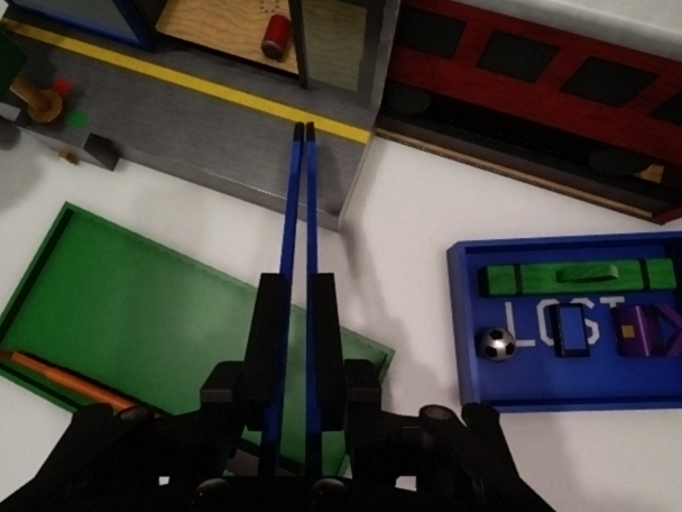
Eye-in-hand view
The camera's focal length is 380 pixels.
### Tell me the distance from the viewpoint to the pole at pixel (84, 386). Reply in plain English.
Depth: 9 inches.

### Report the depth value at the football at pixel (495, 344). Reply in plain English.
9 inches from the camera.

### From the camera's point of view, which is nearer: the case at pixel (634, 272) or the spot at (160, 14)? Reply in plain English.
The case at pixel (634, 272) is in front.

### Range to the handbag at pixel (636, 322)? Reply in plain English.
10 inches from the camera.

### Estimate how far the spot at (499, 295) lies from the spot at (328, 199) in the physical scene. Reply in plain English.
About 5 inches.

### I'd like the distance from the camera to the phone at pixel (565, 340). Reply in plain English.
It's 10 inches away.

